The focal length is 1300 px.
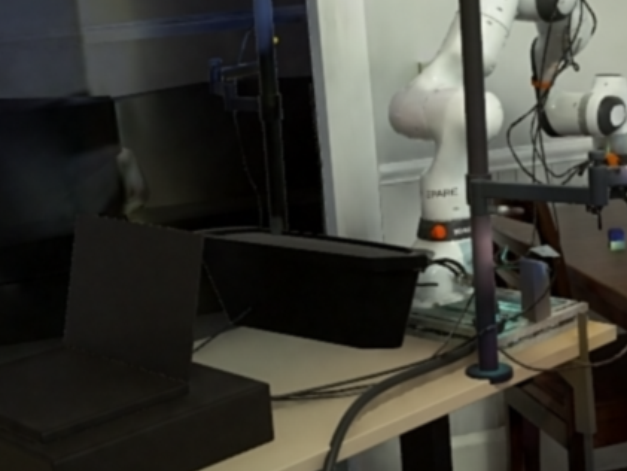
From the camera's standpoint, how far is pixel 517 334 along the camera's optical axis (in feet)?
7.33

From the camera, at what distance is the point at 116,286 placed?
6.682ft

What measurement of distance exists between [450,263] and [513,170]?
1.14m

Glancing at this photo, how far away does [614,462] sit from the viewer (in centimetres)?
361.4

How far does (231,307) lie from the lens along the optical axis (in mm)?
2558

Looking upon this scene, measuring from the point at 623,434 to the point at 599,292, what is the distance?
396 mm

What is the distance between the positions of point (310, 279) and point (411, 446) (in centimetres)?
38.5

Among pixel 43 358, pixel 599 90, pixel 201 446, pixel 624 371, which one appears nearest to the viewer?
pixel 201 446

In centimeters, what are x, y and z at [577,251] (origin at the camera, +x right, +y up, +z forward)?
(60.4, -3.6, 295.4)

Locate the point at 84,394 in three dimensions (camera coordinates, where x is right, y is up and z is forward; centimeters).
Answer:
(-32.6, -22.5, 188.6)

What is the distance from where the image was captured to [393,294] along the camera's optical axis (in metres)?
2.28

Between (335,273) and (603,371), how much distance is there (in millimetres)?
1029

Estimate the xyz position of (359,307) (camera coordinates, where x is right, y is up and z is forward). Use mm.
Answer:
(82, -128, 2310)

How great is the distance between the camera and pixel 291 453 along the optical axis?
188.0 cm

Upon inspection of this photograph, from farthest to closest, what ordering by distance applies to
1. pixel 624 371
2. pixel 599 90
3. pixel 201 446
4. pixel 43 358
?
pixel 624 371 > pixel 599 90 > pixel 43 358 > pixel 201 446

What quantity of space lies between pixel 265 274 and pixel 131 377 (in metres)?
0.56

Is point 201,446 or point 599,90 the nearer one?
point 201,446

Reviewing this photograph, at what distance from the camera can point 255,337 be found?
2469 millimetres

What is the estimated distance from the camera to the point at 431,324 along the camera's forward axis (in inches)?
92.17

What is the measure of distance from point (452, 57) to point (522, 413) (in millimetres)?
1077

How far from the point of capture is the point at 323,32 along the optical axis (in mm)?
3191

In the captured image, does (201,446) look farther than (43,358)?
No
